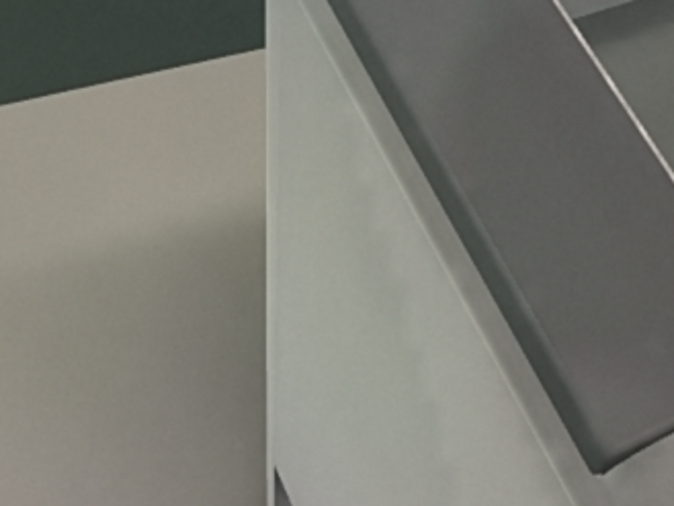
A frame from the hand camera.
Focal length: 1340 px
Along the camera's viewing axis, the point at 425,480 is 23.7 cm out.
The point at 300,162 and the point at 7,150 differ in depth, and the closer of them is the point at 300,162.
Between the point at 232,369 and the point at 623,496, the object deeper in the scene is the point at 232,369.
Looking through the camera, the point at 183,183 is about 56.3 cm away.
